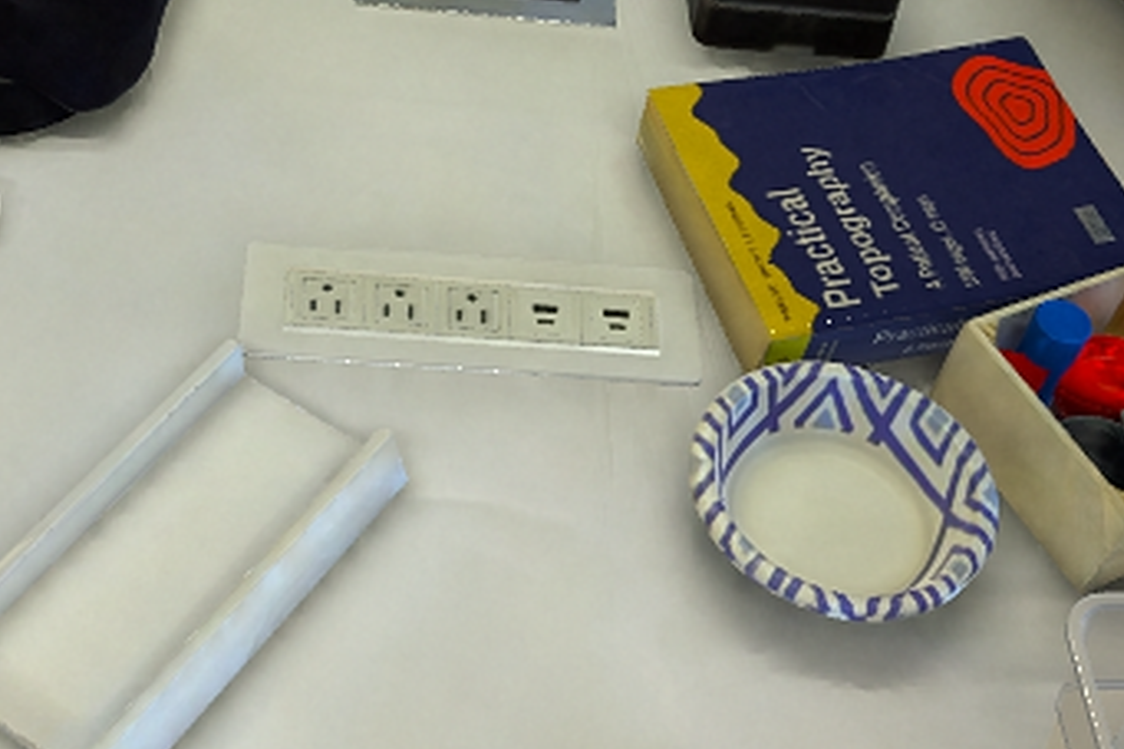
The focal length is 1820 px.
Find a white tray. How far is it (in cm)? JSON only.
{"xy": [176, 552], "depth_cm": 83.5}
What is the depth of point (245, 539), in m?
0.844
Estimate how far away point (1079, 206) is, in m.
0.993
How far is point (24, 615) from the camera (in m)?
0.806
